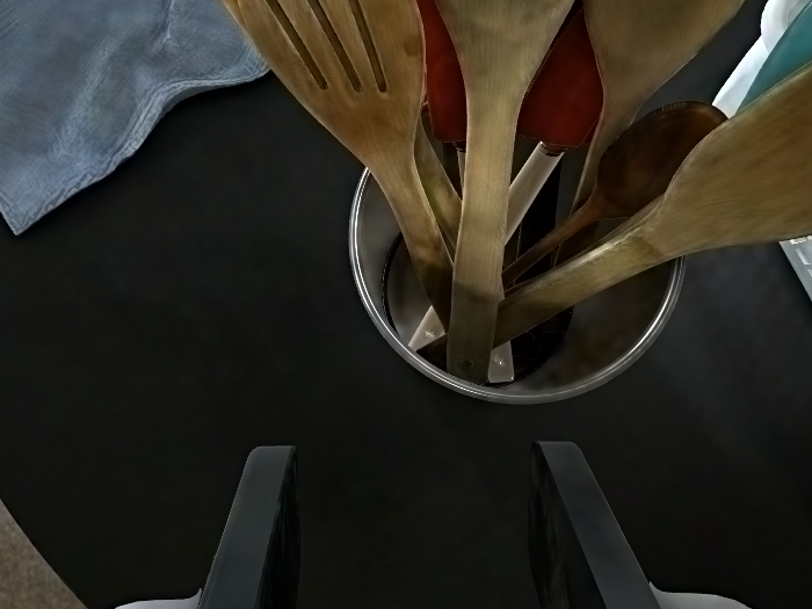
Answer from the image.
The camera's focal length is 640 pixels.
What is the forward (approach-axis) distance from the jaw tips to the wooden spatula at [754, 160] (centimetres)? 12.6 cm forward.
In the photo, does the wooden spatula at [754, 160] appear to the left of the hand? no
Which direction, up or down in its own view, must the hand go to point right at the wooden spoon at [339, 99]? The gripper should go up.
What's the distance between the gripper's fingertips and the spot at pixel [198, 577] (centimetres)? Estimated at 35.7 cm.
For a straight-on approach to the spot at pixel [783, 589], what lateral and vertical repositioning does the gripper need first (centimetres)? 22.9 cm to the right and 22.7 cm down in the gripper frame.
